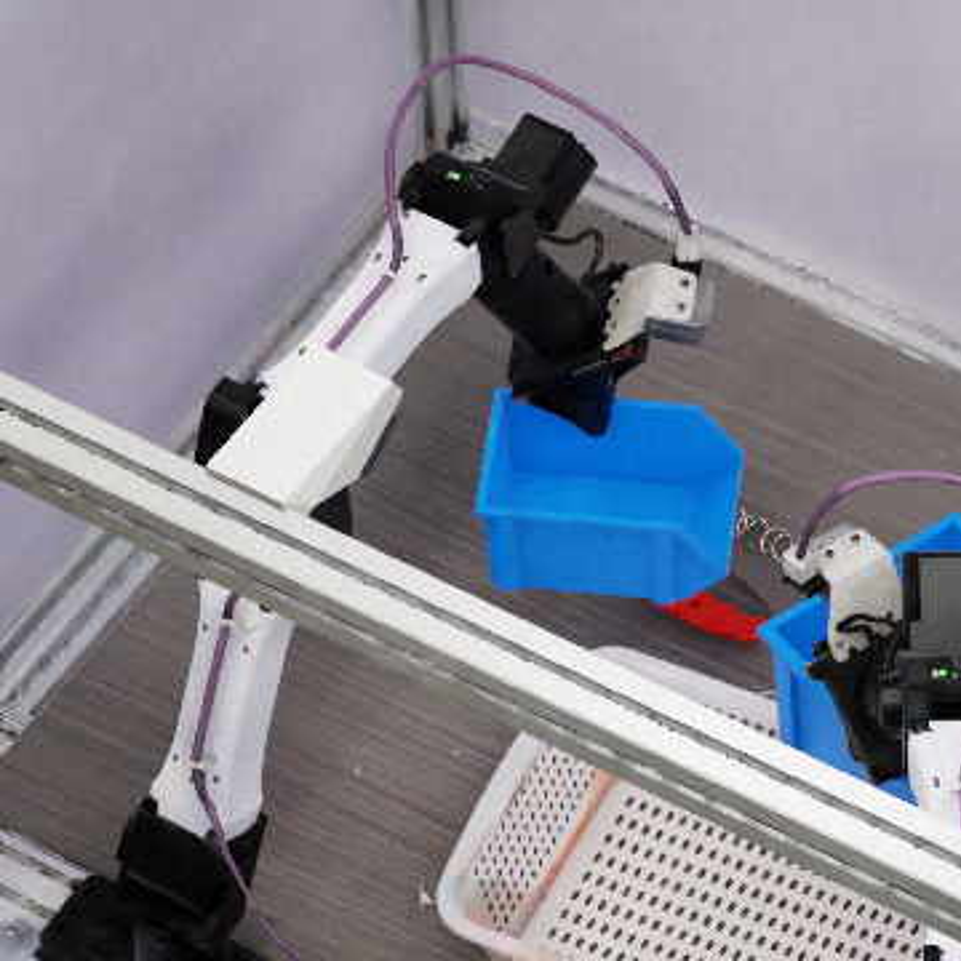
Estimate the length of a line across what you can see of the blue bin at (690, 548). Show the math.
True size ≈ 18.7 cm
Edges: (478, 487), (736, 509)
Size in the image = sqrt((736 - 478)^2 + (509 - 487)^2) = 259 px
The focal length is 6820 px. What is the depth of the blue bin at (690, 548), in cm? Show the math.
Depth = focal length * true size / size in the image = 6820 * 18.7 / 259 = 492.4 cm
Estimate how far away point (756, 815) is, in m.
3.546
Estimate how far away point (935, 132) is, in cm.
490.3
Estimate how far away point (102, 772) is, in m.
4.775
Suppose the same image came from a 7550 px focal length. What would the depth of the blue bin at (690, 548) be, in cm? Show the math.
Depth = focal length * true size / size in the image = 7550 * 18.7 / 259 = 545.1 cm
